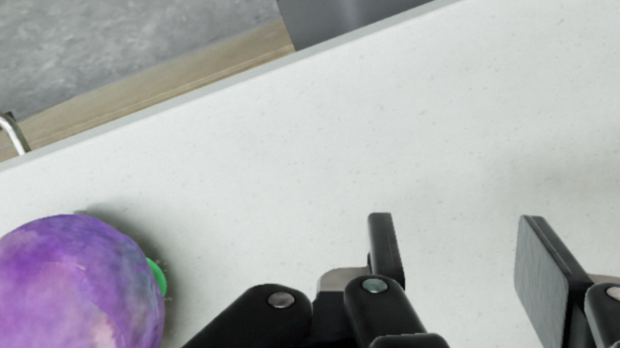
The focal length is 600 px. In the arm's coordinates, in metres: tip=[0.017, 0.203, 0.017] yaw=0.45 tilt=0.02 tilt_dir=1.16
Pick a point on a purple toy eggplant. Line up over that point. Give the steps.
Purple toy eggplant: pixel (46, 329)
Where the gripper would land: (417, 159)
Gap right in the picture ≈ -0.127 m
Gap up in the picture ≈ -0.044 m
Picture right, in the arm's axes = (cos(yaw), sin(yaw)) = (cos(0.45), sin(0.45)) = (0.900, 0.435)
Picture up, in the arm's axes = (-sin(yaw), cos(yaw)) = (-0.435, 0.900)
Move = gap right × picture right + gap up × picture up = -0.127 × (0.900, 0.435) + (-0.044) × (-0.435, 0.900) = (-0.095, -0.095) m
Target = tip + move = (0.017, 0.203) + (-0.095, -0.095) = (-0.078, 0.108) m
Distance to move = √((-0.095)² + (-0.095)²) = 0.134 m
Lined up already (within 0.02 m)? 0.134 ≥ 0.02, so no
